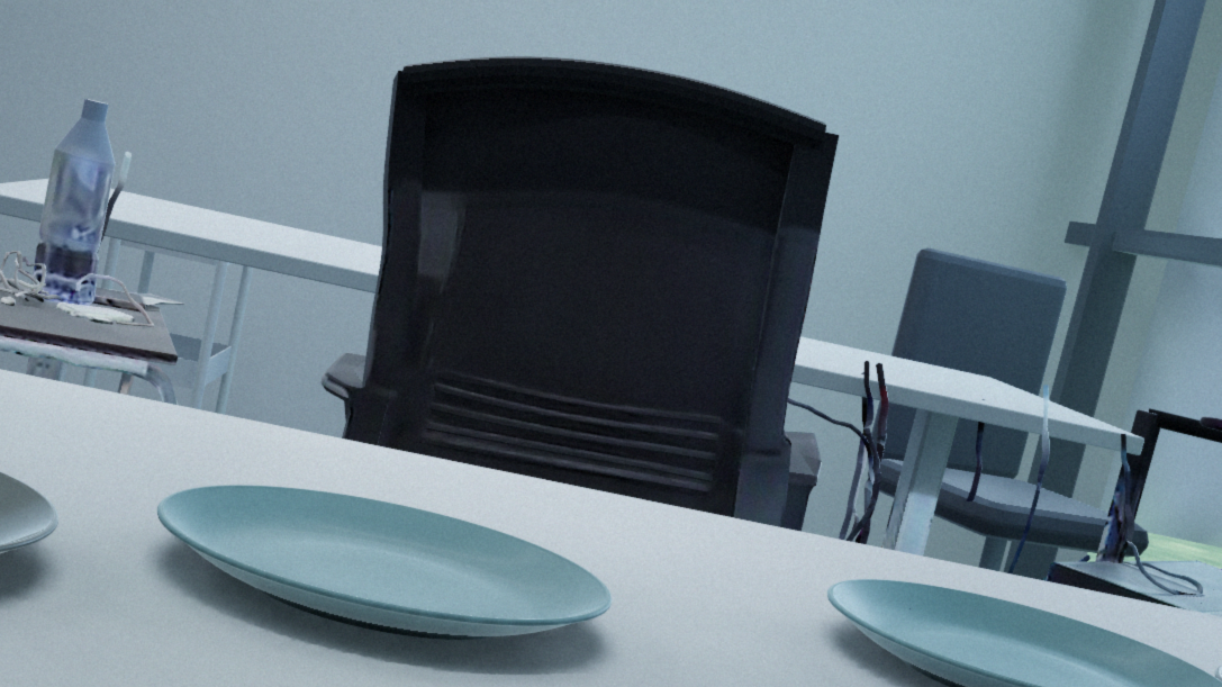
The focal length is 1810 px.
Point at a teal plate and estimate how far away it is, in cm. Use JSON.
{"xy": [372, 571], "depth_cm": 73.5}
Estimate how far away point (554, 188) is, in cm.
190.0
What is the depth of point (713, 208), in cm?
189.3
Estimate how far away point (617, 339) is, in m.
1.906
